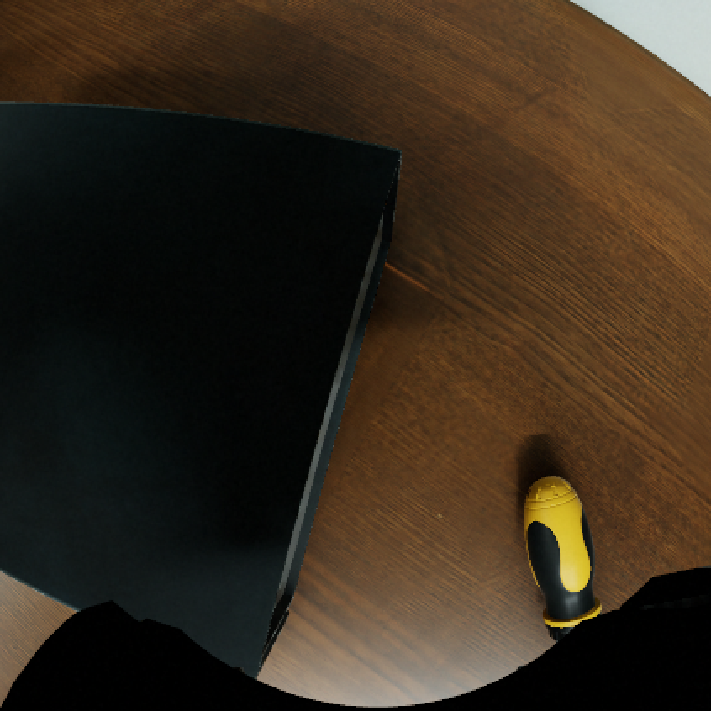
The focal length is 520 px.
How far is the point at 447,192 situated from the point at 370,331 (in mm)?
85

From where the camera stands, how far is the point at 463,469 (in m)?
0.23

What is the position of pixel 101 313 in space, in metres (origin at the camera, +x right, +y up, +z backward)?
(-0.086, 0.015, -0.162)

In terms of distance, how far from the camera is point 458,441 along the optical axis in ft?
0.77

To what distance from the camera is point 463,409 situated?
23.7cm

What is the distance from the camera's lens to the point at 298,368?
0.513 ft

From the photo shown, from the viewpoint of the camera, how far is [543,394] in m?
0.24

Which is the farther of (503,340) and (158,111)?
(503,340)

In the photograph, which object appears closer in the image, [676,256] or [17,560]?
[17,560]

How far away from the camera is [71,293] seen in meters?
0.16

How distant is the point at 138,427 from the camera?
6.05 inches

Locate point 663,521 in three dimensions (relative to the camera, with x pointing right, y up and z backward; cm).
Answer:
(15.8, -8.5, -22.3)

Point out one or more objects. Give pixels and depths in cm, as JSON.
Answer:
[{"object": "black box", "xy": [172, 254], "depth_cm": 16.5}]

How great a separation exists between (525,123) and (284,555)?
25.5cm

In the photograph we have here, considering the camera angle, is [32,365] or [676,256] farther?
[676,256]

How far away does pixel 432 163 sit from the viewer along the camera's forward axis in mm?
260

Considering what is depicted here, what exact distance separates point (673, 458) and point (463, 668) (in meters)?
0.15

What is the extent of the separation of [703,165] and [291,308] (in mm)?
278
